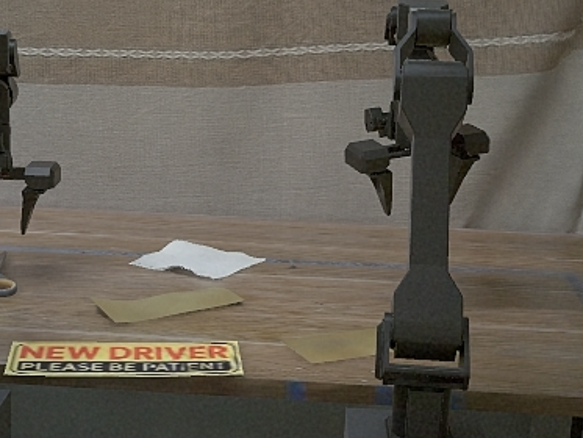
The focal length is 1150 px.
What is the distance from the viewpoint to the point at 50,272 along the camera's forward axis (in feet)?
5.369

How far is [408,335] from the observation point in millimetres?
1125

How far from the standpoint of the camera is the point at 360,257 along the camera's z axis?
1792 mm

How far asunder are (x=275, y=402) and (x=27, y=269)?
137.0 cm

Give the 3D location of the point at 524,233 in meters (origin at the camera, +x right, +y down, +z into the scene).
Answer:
(0.399, 0.025, 1.983)

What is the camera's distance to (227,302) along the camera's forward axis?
153.0 cm

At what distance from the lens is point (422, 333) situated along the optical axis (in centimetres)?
112.4

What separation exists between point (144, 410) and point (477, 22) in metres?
1.460

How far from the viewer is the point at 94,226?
190.1cm

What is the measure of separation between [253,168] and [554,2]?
572mm

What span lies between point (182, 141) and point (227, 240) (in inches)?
8.78

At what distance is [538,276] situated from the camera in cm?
173.8

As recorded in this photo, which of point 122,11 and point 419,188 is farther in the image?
point 122,11

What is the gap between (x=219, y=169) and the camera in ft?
6.528

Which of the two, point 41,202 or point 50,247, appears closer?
point 50,247

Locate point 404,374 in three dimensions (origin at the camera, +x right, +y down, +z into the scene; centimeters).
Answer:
(11.1, 15.3, 113.5)

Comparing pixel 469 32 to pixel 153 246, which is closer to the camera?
pixel 153 246
